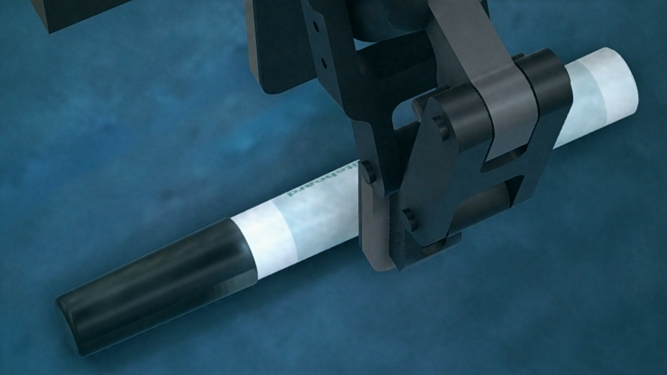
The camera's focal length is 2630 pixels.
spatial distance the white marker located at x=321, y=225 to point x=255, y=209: 1.5 centimetres.
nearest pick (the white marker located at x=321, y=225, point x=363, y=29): Point x=363, y=29.
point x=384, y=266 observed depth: 57.7 centimetres.
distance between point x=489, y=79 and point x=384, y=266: 10.5 centimetres.
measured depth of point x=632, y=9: 64.3 centimetres.
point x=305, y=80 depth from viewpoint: 60.7 centimetres.
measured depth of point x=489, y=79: 48.0 centimetres.
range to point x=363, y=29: 51.0 centimetres.
